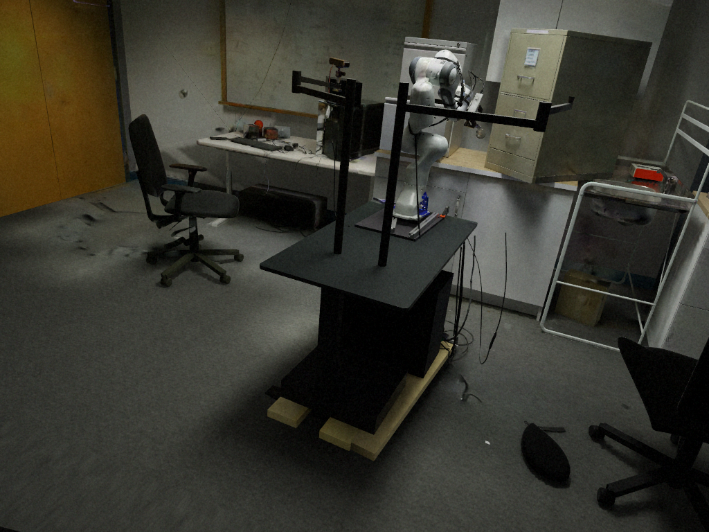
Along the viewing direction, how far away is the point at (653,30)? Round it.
~3.0 m

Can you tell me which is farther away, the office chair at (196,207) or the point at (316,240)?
the office chair at (196,207)

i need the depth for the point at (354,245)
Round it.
~2.1 m

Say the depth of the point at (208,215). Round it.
~3.1 m

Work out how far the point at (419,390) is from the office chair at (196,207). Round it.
~1.9 m

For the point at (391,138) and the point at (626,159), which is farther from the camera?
the point at (626,159)

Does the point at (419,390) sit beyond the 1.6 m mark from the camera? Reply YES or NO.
YES

